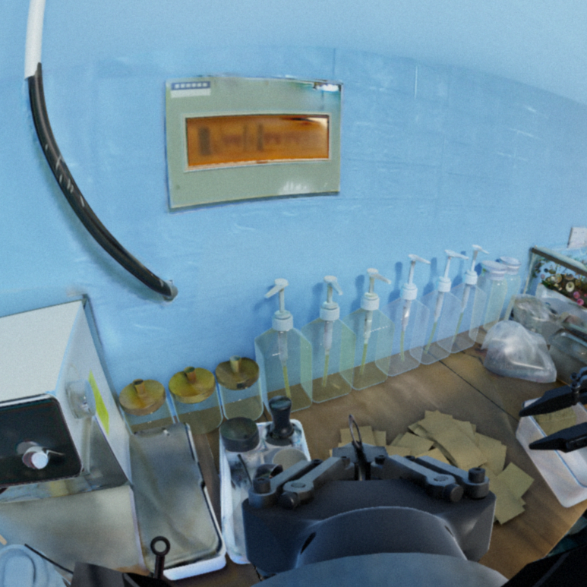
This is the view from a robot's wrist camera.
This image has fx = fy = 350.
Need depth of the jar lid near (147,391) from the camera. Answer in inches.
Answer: 23.7
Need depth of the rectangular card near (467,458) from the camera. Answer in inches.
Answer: 20.9
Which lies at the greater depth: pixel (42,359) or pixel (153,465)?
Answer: pixel (153,465)
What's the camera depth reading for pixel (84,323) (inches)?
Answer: 18.0
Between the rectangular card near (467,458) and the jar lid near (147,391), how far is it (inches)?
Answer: 23.6
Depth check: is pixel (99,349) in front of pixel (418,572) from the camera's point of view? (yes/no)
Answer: No.
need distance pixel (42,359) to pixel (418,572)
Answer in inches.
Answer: 16.5
